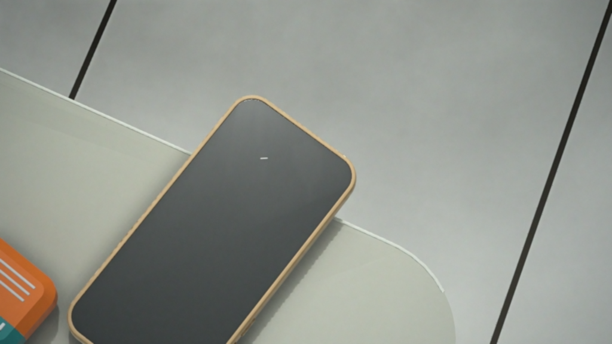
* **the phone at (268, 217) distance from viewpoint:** 0.9 m
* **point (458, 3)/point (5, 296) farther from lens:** Point (458, 3)
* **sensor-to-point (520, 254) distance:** 1.7 m
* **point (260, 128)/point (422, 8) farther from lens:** Point (422, 8)
